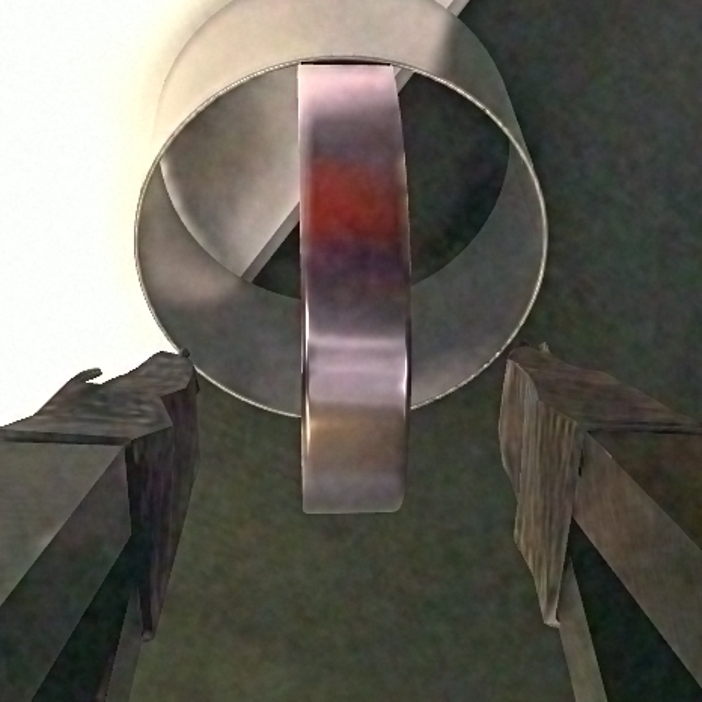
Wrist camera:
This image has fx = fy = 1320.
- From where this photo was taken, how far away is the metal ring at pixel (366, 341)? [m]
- The depth is 0.139 meters.
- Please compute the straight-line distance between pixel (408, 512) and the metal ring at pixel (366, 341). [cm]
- Looks like 11.2 centimeters.
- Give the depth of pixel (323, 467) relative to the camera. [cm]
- The depth is 14.5 centimeters.
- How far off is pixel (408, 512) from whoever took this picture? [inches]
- Estimated at 9.7 inches.
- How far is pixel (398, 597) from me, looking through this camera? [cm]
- I'd say 25.6 centimeters.
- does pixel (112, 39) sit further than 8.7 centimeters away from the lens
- yes
